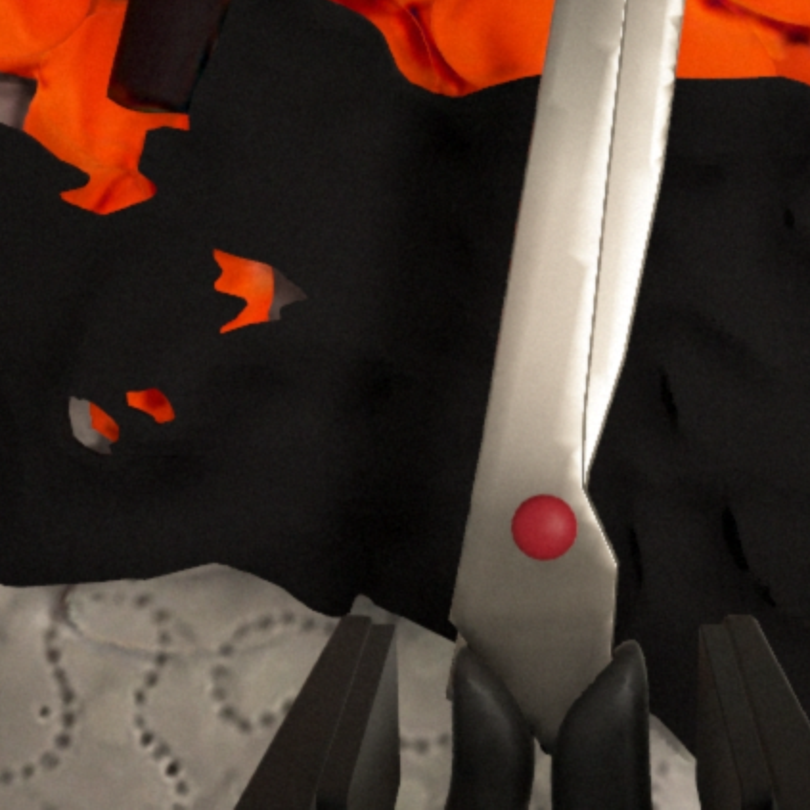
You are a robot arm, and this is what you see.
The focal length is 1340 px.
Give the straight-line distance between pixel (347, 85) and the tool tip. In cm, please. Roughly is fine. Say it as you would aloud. eleven centimetres
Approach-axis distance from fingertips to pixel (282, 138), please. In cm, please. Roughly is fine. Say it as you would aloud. six centimetres
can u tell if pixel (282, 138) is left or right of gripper left
